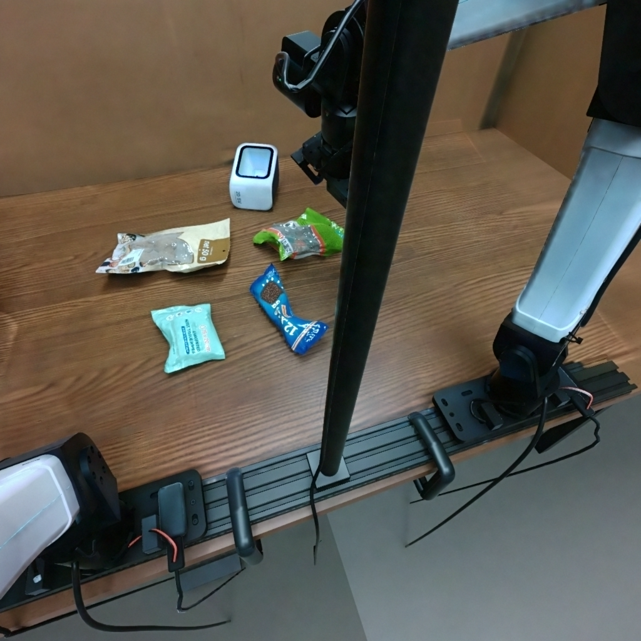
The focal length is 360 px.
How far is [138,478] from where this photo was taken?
0.44m

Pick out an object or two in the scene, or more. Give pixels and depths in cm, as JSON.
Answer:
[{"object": "light teal packet", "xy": [196, 342], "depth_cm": 53.6}, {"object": "blue snack bag", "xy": [291, 332], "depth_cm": 54.7}, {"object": "white barcode scanner", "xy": [262, 179], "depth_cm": 75.7}, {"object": "beige dried food bag", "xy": [196, 245], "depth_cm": 67.3}]

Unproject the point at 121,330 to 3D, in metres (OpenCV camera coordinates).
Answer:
(-0.316, 0.016, 0.579)

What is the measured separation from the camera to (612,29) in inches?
8.07

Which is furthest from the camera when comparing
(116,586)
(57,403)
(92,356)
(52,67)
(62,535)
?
(52,67)

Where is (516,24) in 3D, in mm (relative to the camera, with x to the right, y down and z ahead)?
(136, -206, 253)

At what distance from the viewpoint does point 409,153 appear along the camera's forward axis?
0.12 m

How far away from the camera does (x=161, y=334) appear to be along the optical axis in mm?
576

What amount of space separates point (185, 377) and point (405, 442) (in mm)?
319

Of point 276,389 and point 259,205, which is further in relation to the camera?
point 259,205

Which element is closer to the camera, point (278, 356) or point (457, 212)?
point (278, 356)

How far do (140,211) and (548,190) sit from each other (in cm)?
93.9

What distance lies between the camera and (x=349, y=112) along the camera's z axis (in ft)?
1.30

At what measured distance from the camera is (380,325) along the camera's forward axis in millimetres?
598

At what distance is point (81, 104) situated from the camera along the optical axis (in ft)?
2.37

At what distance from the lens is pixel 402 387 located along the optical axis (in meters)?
0.53

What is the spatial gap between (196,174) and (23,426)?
644mm

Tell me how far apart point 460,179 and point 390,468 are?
74.4 centimetres
